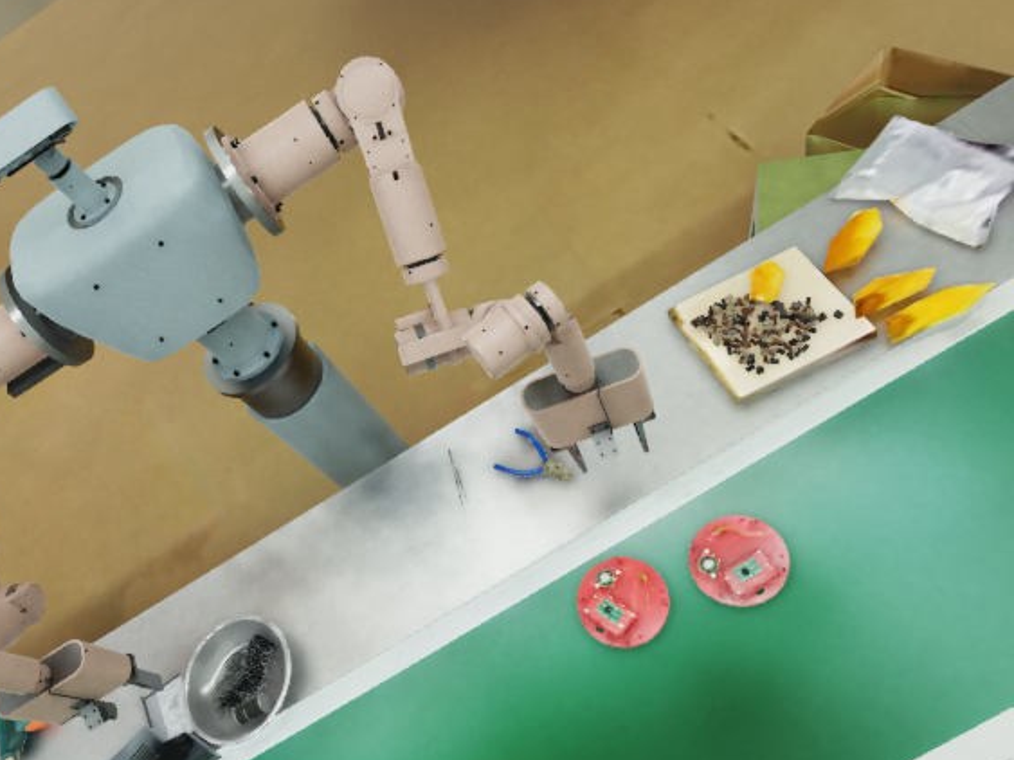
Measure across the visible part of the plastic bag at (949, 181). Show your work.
Actual size ≈ 21.2 cm
Opposite edges: (864, 152), (1000, 199)
Size in the image = √((1000 - 864)² + (199 - 152)²) = 144 px
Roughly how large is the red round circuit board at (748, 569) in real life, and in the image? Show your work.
Actual size ≈ 12.6 cm
Opposite edges: (704, 526), (774, 595)
Size in the image = √((774 - 704)² + (595 - 526)²) = 98 px
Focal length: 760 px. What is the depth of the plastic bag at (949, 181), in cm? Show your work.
Depth = focal length · actual size / size in the image = 760 · 21.2 / 144 = 111.9 cm
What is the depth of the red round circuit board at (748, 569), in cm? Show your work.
Depth = focal length · actual size / size in the image = 760 · 12.6 / 98 = 97.7 cm
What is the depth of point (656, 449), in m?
1.15
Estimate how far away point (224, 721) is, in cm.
119.9
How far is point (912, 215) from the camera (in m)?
1.15
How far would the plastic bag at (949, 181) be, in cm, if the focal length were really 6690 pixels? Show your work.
Depth = focal length · actual size / size in the image = 6690 · 21.2 / 144 = 984.9 cm
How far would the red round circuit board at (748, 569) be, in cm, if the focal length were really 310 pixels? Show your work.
Depth = focal length · actual size / size in the image = 310 · 12.6 / 98 = 39.9 cm
